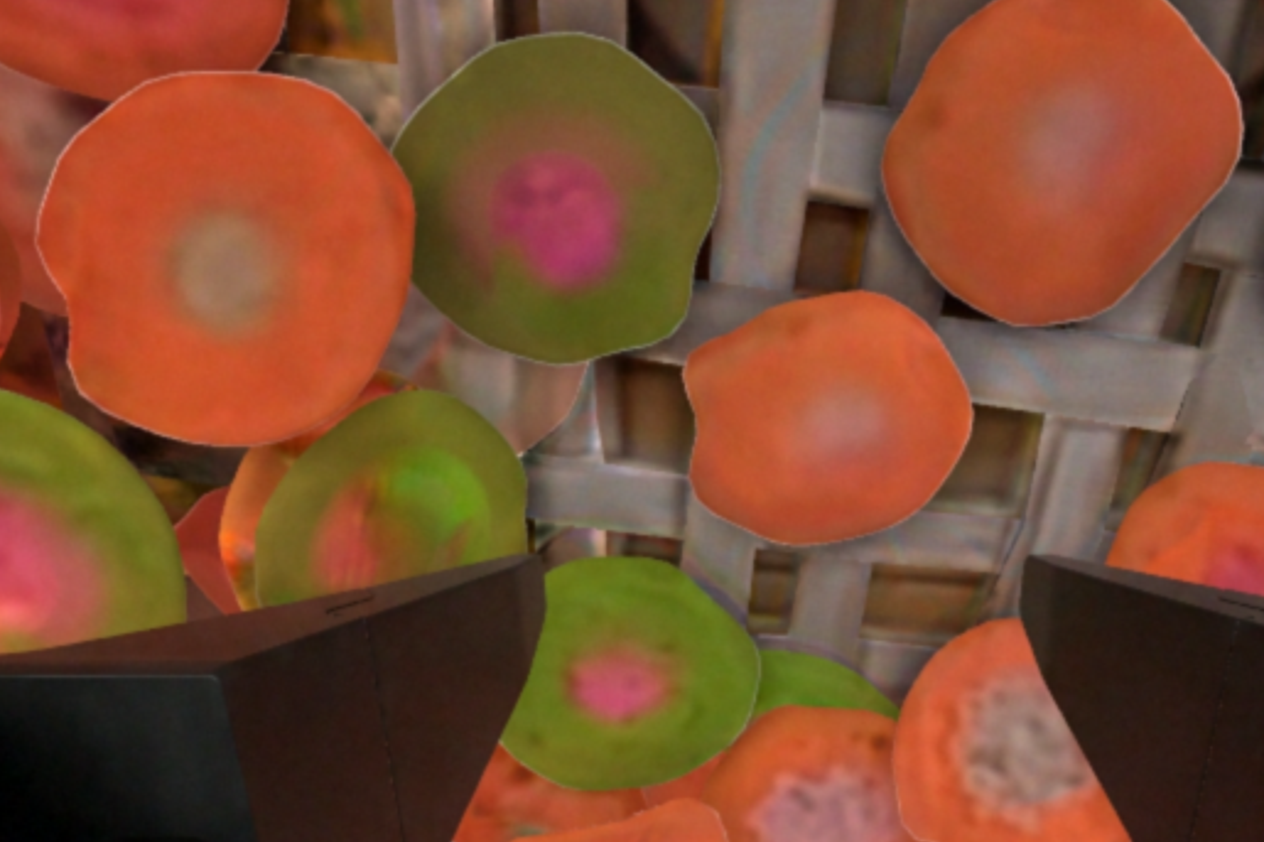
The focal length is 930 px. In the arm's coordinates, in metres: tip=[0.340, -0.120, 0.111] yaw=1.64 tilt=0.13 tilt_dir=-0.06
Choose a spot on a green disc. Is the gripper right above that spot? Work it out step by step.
Green disc: at (614, 644)
Spot straight below the gripper: (779, 405)
Offset right in the image ≈ -0.038 m
Offset up in the image ≈ -0.057 m
Image right, in the arm's axes = (cos(yaw), sin(yaw)) = (cos(1.64), sin(1.64)) = (-0.069, 0.998)
Image up, in the arm's axes = (-sin(yaw), cos(yaw)) = (-0.998, -0.069)
Move = offset right * image right + offset up * image up = -0.038 * (-0.069, 0.998) + (-0.057) * (-0.998, -0.069) = (0.060, -0.034) m
Target = tip + move = (0.340, -0.120) + (0.060, -0.034) = (0.400, -0.154) m
Distance to move = sqrt(0.060^2 + (-0.034)^2) = 0.069 m
Lined up (within 0.02 m)? 0.069 >= 0.02, so no
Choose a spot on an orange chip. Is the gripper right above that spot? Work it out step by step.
Orange chip: at (857, 371)
Spot straight below the gripper: (779, 405)
Offset right in the image ≈ 0.016 m
Offset up in the image ≈ 0.008 m
Image right, in the arm's axes = (cos(yaw), sin(yaw)) = (cos(1.64), sin(1.64)) = (-0.069, 0.998)
Image up, in the arm's axes = (-sin(yaw), cos(yaw)) = (-0.998, -0.069)
Move = offset right * image right + offset up * image up = 0.016 * (-0.069, 0.998) + 0.008 * (-0.998, -0.069) = (-0.009, 0.015) m
Target = tip + move = (0.340, -0.120) + (-0.009, 0.015) = (0.331, -0.105) m
Distance to move = sqrt((-0.009)^2 + 0.015^2) = 0.017 m
Lined up (within 0.02 m)? 0.017 < 0.02, so yes
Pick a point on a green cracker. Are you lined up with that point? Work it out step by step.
Green cracker: at (514, 229)
Spot straight below the gripper: (779, 405)
Offset right in the image ≈ -0.051 m
Offset up in the image ≈ 0.039 m
Image right, in the arm's axes = (cos(yaw), sin(yaw)) = (cos(1.64), sin(1.64)) = (-0.069, 0.998)
Image up, in the arm's axes = (-sin(yaw), cos(yaw)) = (-0.998, -0.069)
Move = offset right * image right + offset up * image up = -0.051 * (-0.069, 0.998) + 0.039 * (-0.998, -0.069) = (-0.035, -0.054) m
Target = tip + move = (0.340, -0.120) + (-0.035, -0.054) = (0.305, -0.174) m
Distance to move = sqrt((-0.035)^2 + (-0.054)^2) = 0.064 m
Lined up (within 0.02 m)? 0.064 >= 0.02, so no
